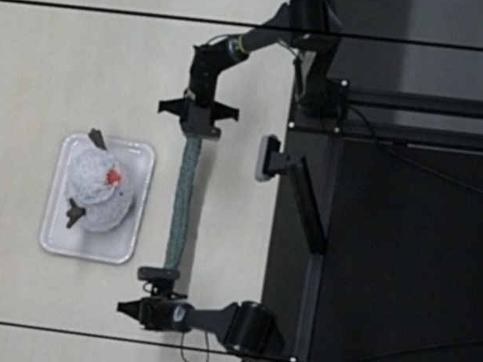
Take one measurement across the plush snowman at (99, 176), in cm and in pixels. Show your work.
True span ≈ 18.4 cm
Endpoints: (95, 231), (103, 141)
Apparent span = sqrt((103 - 95)^2 + (231 - 141)^2) = 90 px
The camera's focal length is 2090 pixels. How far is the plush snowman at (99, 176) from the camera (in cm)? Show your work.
Distance from the camera = focal length * true span / apparent span = 2090 * 18.4 / 90 = 427.3 cm
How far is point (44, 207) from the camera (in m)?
4.363
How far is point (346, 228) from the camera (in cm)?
424.5
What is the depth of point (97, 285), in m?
4.293
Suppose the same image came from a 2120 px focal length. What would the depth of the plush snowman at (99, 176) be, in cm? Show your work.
Distance from the camera = focal length * true span / apparent span = 2120 * 18.4 / 90 = 433.4 cm
